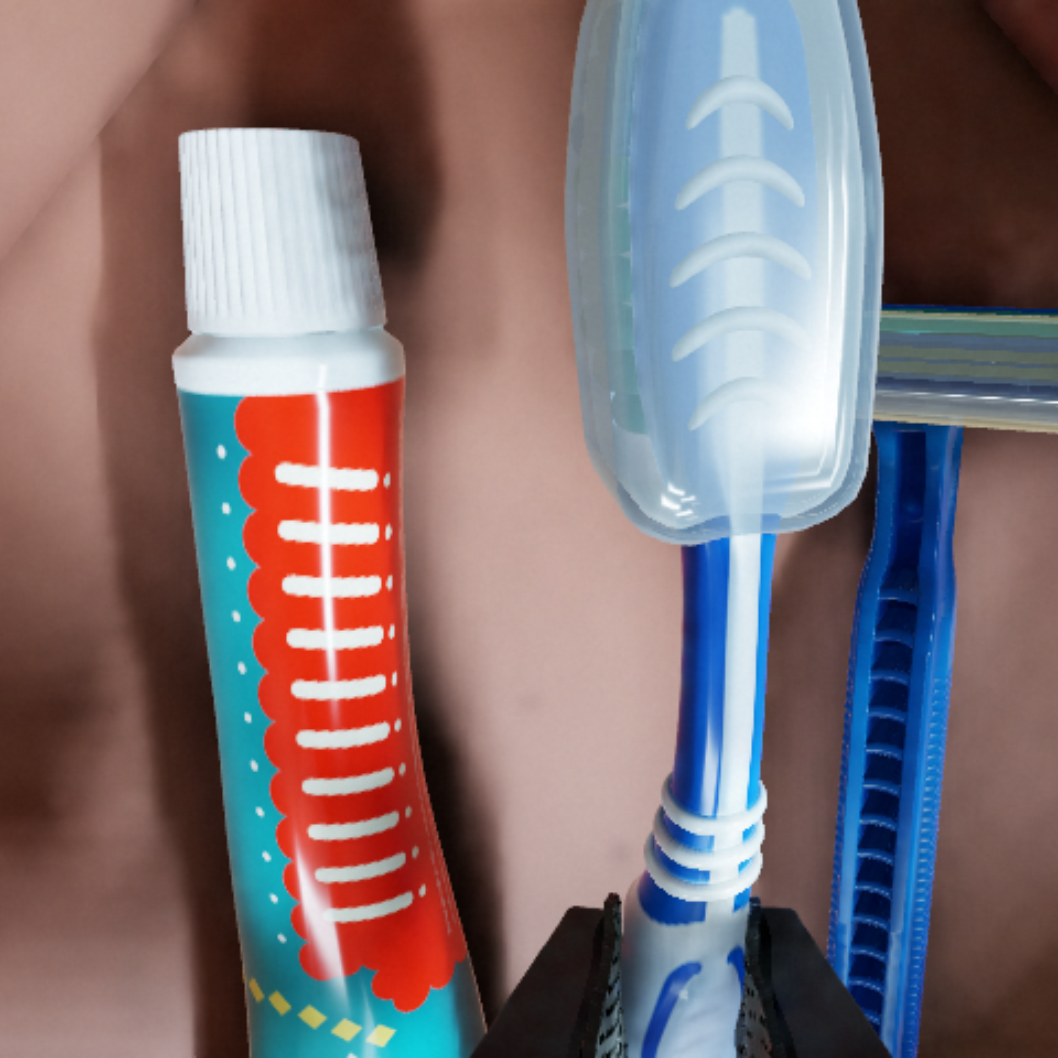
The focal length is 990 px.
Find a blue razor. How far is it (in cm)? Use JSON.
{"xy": [911, 719], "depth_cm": 10.4}
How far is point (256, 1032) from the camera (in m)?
0.110
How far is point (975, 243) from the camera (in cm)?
10.2
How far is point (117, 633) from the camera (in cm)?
11.2
